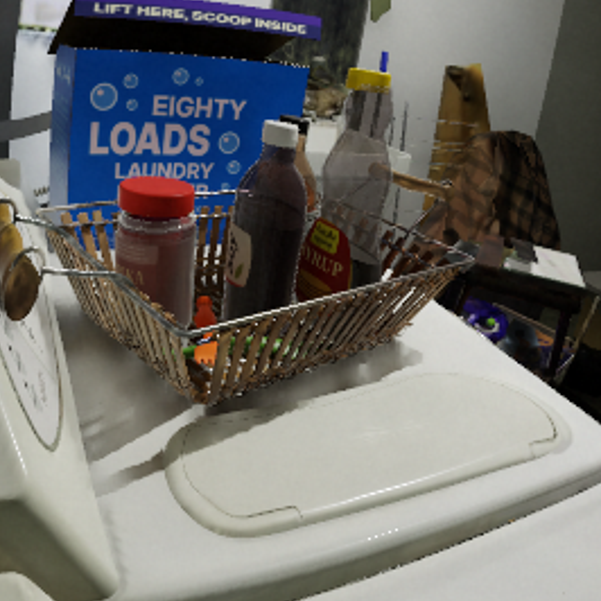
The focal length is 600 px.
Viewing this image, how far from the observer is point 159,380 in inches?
18.04

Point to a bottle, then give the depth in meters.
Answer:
(260, 251), 0.506 meters

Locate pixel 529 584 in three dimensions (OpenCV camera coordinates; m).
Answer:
(0.136, 0.170, 0.314)

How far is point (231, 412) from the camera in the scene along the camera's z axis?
435 mm

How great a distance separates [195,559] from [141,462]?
0.288ft

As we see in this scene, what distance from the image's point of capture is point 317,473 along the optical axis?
37.7 centimetres

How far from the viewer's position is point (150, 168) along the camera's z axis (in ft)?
2.205

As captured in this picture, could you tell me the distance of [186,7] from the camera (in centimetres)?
60.9

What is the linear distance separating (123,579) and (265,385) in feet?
0.722

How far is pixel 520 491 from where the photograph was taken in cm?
39.2

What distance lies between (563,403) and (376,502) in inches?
9.76

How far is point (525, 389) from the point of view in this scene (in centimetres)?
52.5

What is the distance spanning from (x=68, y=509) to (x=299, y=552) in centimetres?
13.1

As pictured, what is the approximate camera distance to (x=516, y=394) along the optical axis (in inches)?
19.72

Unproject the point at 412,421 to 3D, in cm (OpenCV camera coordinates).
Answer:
(8.4, 9.2, 44.4)
